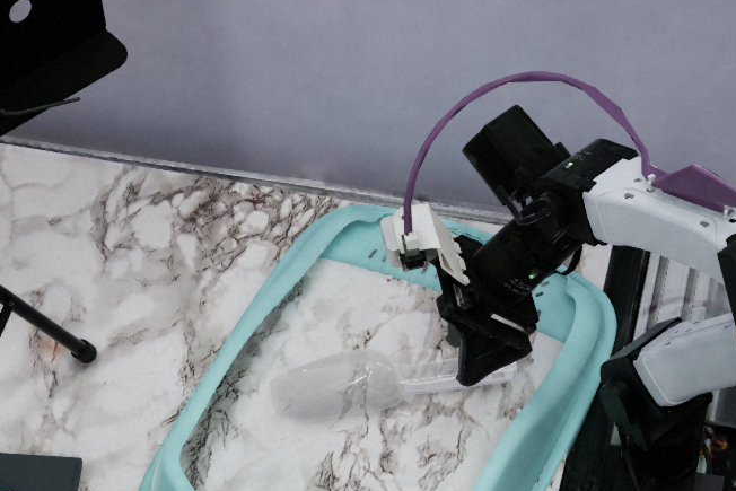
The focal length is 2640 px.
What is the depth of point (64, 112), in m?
2.589
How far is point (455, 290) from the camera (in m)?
2.262
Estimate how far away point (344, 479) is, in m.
2.351
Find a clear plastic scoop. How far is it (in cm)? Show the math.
Location: (338, 393)
Endpoints: (361, 348), (371, 411)
Span in the image = √((371 - 361)² + (411 - 348)²) = 64 px
Real span ≈ 5.8 cm
Distance from the camera = focal length × real span / span in the image = 2640 × 5.8 / 64 = 239.2 cm
